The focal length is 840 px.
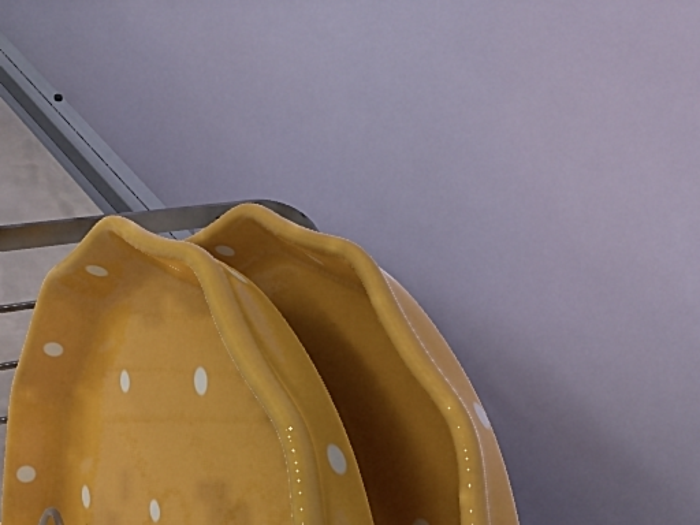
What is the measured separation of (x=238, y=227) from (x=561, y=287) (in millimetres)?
161

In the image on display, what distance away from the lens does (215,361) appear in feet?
0.67

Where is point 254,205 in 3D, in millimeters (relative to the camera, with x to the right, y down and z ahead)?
(-26, -16, 230)

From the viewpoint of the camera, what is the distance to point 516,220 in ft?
1.15

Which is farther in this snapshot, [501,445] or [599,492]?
[501,445]

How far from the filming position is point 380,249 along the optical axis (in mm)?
418

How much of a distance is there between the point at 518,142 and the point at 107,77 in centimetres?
32.4

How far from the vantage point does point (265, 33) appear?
0.43 meters

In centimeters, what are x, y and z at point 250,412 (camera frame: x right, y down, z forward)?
(-2.3, 3.4, 19.1)

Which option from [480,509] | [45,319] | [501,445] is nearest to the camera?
[480,509]

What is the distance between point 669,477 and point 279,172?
24.6 centimetres

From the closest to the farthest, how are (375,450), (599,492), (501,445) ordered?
(375,450), (599,492), (501,445)

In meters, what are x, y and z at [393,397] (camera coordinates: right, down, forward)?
(0.011, 0.033, 0.206)

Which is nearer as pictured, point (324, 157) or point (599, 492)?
point (599, 492)

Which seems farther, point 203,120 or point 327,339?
point 203,120

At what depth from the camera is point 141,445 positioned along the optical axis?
0.785 ft

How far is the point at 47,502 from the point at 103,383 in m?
0.06

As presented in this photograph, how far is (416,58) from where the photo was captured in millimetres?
361

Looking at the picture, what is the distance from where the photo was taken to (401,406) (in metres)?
0.20

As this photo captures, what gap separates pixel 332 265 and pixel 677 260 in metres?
0.15

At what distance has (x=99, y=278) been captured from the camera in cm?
24.3

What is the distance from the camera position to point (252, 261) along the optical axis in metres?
0.25

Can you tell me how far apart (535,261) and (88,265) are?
0.624ft
